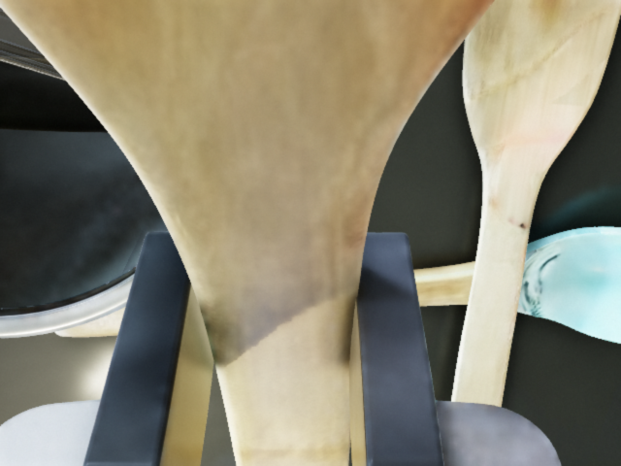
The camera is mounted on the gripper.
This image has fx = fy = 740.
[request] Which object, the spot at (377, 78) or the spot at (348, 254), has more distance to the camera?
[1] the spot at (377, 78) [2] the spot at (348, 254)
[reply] 2
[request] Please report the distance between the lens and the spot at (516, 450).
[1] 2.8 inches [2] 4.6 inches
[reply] 1
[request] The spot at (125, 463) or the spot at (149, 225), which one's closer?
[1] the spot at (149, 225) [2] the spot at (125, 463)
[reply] 2
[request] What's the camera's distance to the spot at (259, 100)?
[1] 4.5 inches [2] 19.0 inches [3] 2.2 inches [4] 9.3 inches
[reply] 3
